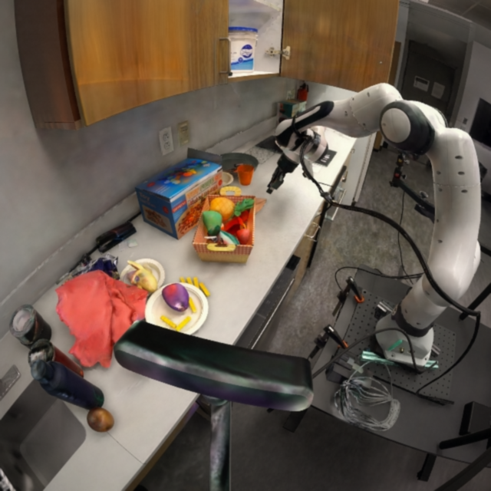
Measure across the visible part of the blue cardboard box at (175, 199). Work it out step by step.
Physical size ≈ 36.8 cm
Opposite edges: (145, 222), (221, 165)
Size in the image = √((221 - 145)² + (222 - 165)²) = 95 px
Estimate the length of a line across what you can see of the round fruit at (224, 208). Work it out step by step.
Physical size ≈ 12.4 cm
Opposite edges: (209, 208), (245, 210)
Size in the image = √((245 - 209)² + (210 - 208)²) = 36 px
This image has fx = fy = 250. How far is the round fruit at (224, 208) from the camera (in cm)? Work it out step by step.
Depth = focal length · physical size / size in the image = 250 · 12.4 / 36 = 86.1 cm
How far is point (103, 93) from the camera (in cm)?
32.9
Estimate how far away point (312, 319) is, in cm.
159.7
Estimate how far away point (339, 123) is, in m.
0.541
